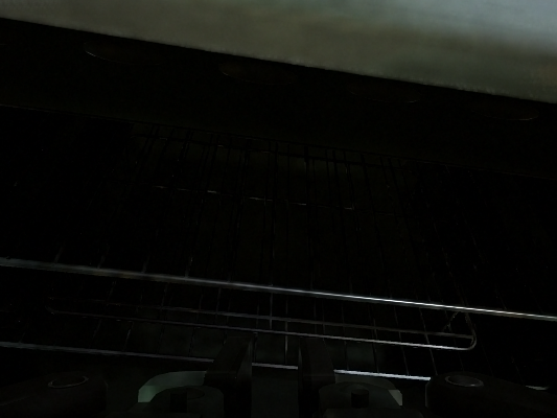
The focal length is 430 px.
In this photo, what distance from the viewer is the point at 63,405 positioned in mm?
64

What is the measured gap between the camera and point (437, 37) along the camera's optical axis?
0.291 feet

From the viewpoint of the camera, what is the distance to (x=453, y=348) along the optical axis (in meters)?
0.330

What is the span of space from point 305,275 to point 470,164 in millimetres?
446

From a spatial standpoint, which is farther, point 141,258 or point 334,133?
point 141,258

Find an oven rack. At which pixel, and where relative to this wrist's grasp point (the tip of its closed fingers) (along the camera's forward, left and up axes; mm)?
(456, 307), offset (169, -121, -21)

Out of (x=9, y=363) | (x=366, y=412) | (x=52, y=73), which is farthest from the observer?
(x=9, y=363)

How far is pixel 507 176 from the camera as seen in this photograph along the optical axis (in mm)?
514

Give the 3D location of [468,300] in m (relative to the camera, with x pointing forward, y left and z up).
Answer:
(0.568, -0.254, -0.122)

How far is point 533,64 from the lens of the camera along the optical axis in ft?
0.308

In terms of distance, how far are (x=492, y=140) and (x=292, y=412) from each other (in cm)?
39.5

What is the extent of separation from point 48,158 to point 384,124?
398 mm

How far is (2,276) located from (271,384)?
29.6cm

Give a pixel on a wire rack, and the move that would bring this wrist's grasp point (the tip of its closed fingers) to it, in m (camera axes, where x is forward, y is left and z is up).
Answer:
(158, 320), offset (0.194, 0.086, -0.035)

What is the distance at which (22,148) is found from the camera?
0.353 meters

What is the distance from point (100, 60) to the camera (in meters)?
0.164

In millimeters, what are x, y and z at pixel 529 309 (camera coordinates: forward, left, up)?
(415, -245, -99)

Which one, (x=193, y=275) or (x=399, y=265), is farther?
(x=399, y=265)

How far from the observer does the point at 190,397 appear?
7.4cm
